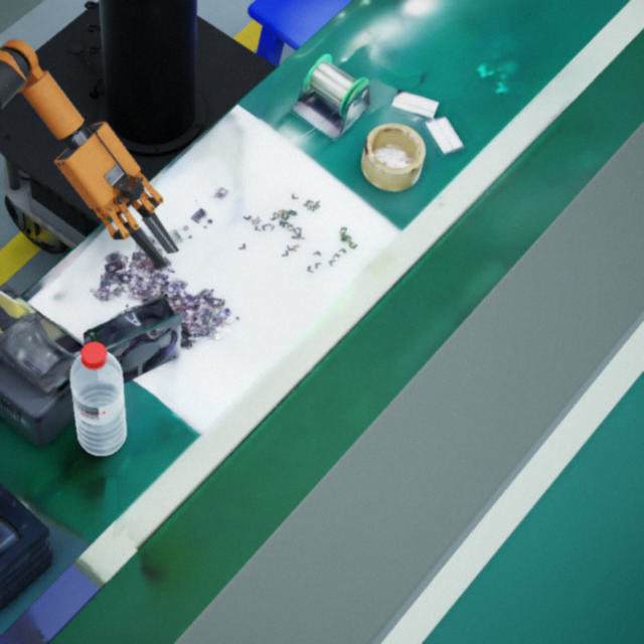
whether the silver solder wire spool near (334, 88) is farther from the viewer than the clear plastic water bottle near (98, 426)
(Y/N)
Y

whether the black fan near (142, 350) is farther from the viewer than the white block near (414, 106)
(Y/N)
N

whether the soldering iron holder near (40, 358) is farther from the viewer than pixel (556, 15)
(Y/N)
N

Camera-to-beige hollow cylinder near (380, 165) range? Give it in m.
The depth is 2.15 metres.

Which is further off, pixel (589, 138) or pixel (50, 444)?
Pixel (589, 138) is the farther one.

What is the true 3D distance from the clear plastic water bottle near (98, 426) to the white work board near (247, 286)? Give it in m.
roughly 0.34 metres

